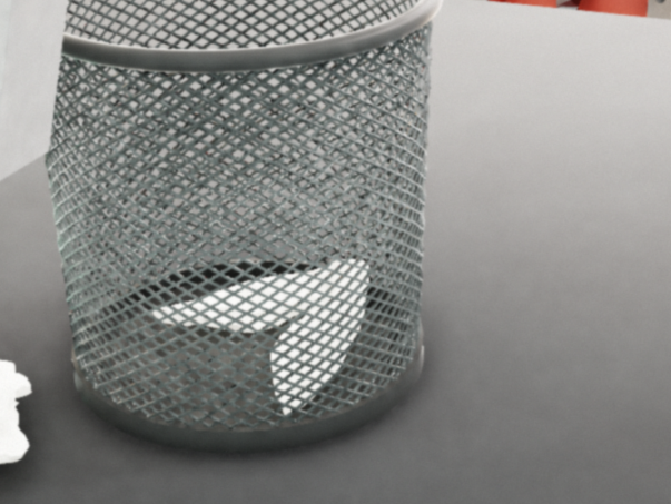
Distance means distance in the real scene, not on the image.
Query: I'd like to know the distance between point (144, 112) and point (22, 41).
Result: 11.6 centimeters.
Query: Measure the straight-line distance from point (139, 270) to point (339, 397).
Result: 6.0 centimeters.
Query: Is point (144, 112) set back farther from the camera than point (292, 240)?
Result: Yep.
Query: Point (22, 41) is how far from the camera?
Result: 25.7 centimeters.
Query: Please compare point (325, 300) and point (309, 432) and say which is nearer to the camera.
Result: Point (309, 432).
